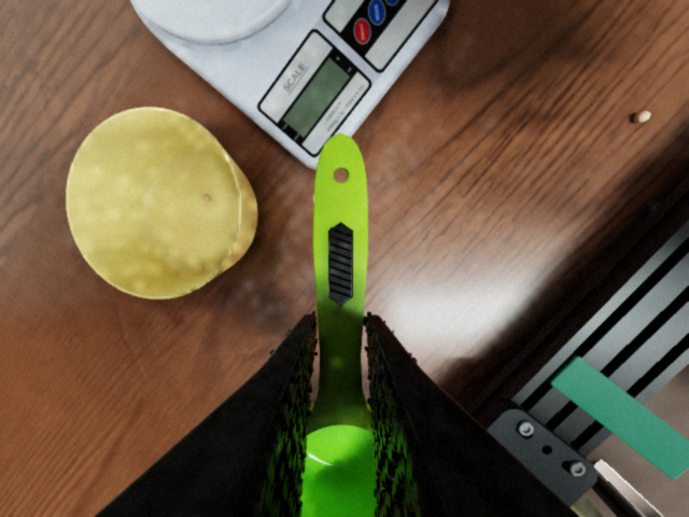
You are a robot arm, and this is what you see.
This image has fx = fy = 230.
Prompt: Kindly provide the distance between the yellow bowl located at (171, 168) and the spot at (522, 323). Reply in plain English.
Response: ~305 mm

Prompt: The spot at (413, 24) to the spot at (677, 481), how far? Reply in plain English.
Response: Just about 1741 mm.

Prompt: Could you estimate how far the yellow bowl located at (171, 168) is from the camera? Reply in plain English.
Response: I'd say 190 mm.

